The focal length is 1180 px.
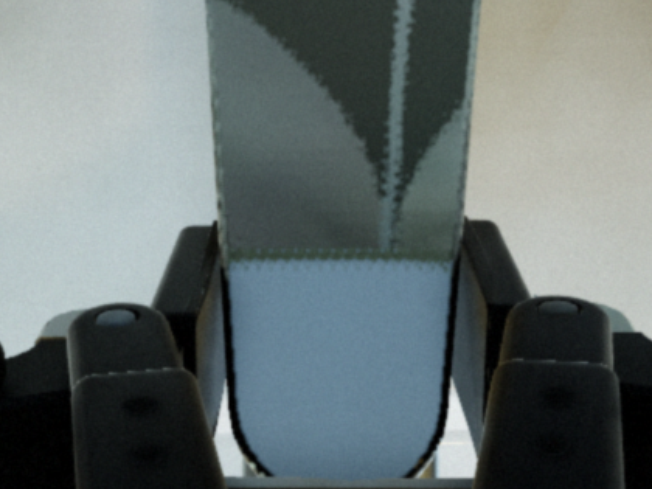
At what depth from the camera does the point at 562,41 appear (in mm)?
342

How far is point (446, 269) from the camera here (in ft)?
0.53

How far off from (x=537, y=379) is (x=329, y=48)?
3.20 inches

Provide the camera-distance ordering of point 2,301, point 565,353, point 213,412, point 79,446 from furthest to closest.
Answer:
point 2,301 > point 213,412 > point 565,353 > point 79,446

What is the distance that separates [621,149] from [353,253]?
195mm

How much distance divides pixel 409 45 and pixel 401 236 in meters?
0.03

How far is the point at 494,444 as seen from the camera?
9.8cm

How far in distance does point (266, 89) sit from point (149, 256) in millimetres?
163

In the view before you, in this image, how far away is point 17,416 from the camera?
12.8cm

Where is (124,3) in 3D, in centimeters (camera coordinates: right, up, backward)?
(-5.8, 6.9, -34.1)

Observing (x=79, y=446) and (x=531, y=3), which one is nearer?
(x=79, y=446)

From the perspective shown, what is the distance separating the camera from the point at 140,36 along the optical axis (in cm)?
34.0

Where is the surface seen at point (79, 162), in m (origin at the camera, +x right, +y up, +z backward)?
(-0.069, 0.023, -0.333)

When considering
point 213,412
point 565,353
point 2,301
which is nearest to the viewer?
point 565,353

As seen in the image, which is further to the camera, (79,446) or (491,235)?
(491,235)

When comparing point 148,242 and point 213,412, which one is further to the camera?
point 148,242

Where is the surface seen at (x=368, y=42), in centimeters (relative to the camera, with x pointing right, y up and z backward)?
(0.6, 3.0, -17.7)

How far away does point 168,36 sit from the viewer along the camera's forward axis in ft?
1.11

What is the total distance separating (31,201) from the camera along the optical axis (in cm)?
33.1

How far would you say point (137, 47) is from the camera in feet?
1.11

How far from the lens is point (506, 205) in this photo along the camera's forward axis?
0.33 metres

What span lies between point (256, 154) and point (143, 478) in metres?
0.08

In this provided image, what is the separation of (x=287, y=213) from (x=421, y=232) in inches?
0.73
